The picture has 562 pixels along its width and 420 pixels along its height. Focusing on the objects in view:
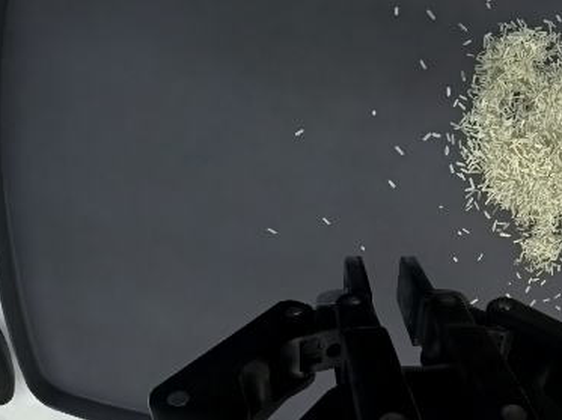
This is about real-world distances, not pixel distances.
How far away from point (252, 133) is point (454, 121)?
130 mm

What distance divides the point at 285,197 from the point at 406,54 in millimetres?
121

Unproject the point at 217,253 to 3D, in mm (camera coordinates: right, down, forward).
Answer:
(-45, 30, 288)

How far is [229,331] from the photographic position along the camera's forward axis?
30.5 cm

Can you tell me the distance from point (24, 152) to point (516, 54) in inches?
14.07

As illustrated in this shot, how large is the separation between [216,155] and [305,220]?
0.07 metres

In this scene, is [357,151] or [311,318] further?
[357,151]

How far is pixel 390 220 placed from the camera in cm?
26.8

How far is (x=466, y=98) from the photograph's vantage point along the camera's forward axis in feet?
0.78

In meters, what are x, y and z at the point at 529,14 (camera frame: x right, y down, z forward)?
(0.158, -0.135, 0.217)

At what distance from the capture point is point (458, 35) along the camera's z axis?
0.751 ft

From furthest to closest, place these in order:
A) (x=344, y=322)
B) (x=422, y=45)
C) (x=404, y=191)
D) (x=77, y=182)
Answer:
(x=77, y=182) → (x=404, y=191) → (x=422, y=45) → (x=344, y=322)

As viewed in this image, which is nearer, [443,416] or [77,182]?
[443,416]

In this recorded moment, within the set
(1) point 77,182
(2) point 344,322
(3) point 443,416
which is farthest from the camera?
(1) point 77,182

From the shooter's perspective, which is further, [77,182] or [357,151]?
[77,182]

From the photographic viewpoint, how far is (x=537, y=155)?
23.4 cm

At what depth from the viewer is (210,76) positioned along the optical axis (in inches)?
10.01

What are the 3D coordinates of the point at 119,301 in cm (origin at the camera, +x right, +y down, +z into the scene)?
(-13.1, 7.1, 30.9)

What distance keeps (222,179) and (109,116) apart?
0.307 ft

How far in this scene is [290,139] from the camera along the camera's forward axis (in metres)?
0.26

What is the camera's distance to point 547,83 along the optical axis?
0.22 m

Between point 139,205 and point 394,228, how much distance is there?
0.585 ft

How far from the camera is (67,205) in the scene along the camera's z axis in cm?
29.1
